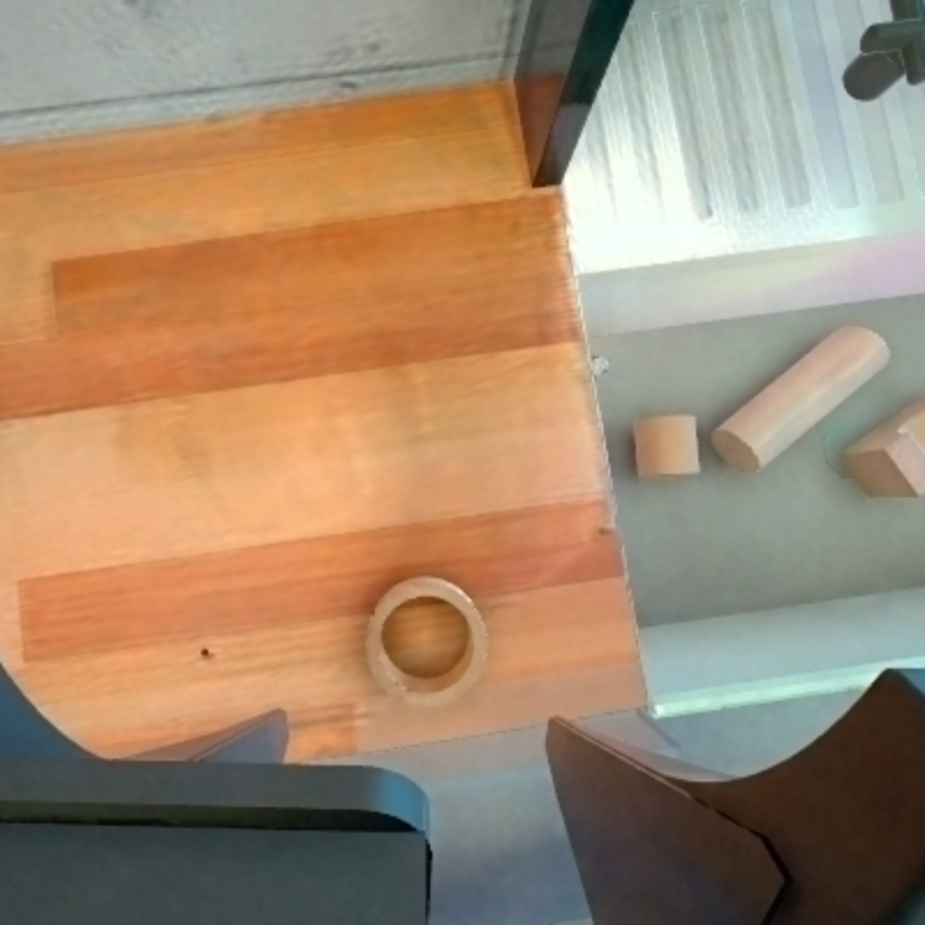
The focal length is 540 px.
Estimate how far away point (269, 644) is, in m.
0.197
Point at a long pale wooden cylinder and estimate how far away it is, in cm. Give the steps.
Position in the image: (792, 396)
Edges: (781, 374), (820, 420)
Span in pixels = sqrt((820 - 781)**2 + (420 - 374)**2) = 60 px
True span ~ 2.9 cm
Distance = focal length * true span / span in pixels = 540 * 2.9 / 60 = 26.1 cm
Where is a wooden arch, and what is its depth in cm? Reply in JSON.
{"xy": [903, 438], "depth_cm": 26.5}
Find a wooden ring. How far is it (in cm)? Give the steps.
Position in the image: (440, 690)
Edges: (425, 578), (425, 707)
Span in pixels = 707 - 578 = 129 px
True span ~ 4.2 cm
Distance = focal length * true span / span in pixels = 540 * 4.2 / 129 = 17.6 cm
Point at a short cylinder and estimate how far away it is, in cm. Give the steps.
Position in the image: (657, 438)
Edges: (664, 416), (668, 476)
Span in pixels = sqrt((668 - 664)**2 + (476 - 416)**2) = 60 px
True span ~ 3.0 cm
Distance = focal length * true span / span in pixels = 540 * 3.0 / 60 = 27.0 cm
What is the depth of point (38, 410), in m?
0.204
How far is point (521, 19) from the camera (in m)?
0.187
